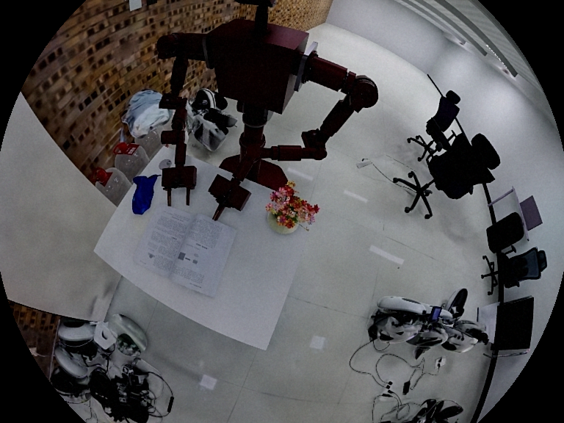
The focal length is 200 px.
Tell me whether the blue cloth seen at x=145, y=202 is closer to the camera than the point at x=222, y=44.
nope

Tell me whether the point at x=139, y=106 is closer to the camera than the point at x=205, y=261.
nope

Tell me whether the point at x=171, y=259 is closer to the camera than the point at x=129, y=319.
yep

Tell me whether the point at x=217, y=74 is closer to the camera than the point at x=311, y=62.
nope

If I'm looking through this camera, how far away is the cream flower pot seen at x=286, y=214?
63.9 centimeters

